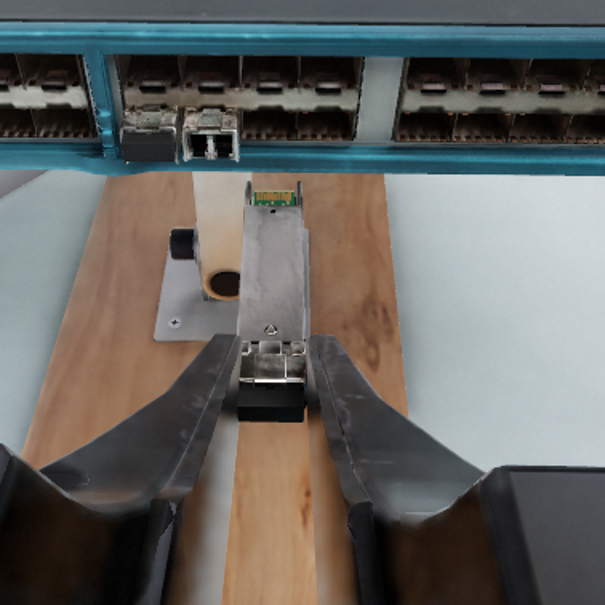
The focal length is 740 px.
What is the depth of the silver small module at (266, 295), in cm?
14.6
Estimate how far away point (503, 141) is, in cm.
19.1
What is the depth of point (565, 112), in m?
0.18
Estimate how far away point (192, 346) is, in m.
0.47
